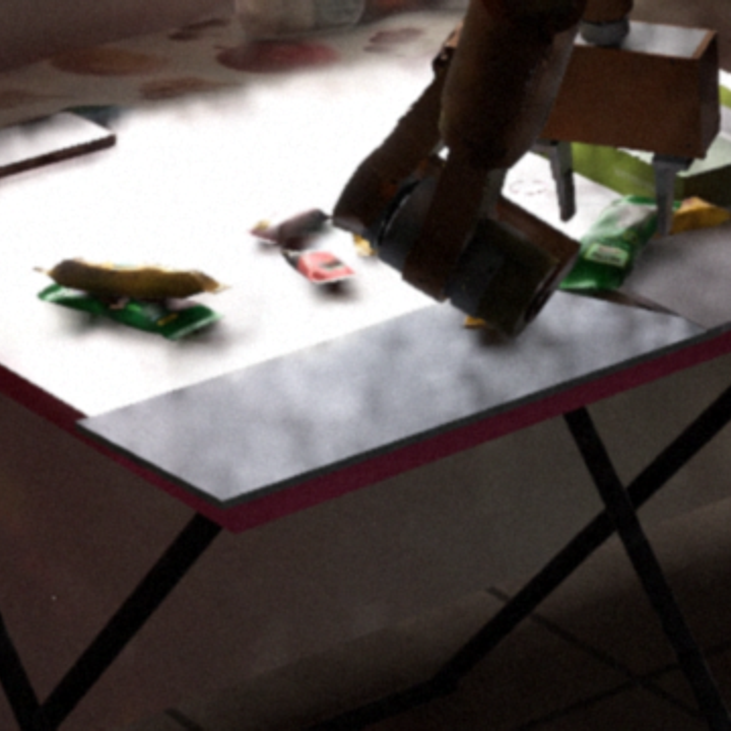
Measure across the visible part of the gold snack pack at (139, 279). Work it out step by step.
Physical span: about 14.4 cm
Opposite edges: (32, 268), (227, 289)
Apparent span = sqrt((227 - 32)^2 + (289 - 268)^2) = 196 px
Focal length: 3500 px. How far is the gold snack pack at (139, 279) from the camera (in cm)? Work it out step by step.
Depth = focal length * physical span / apparent span = 3500 * 14.4 / 196 = 257.1 cm
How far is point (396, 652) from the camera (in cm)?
353.6
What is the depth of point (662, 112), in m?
2.510
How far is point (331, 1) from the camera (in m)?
3.080
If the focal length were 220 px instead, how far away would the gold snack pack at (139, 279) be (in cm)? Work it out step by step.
Depth = focal length * physical span / apparent span = 220 * 14.4 / 196 = 16.2 cm
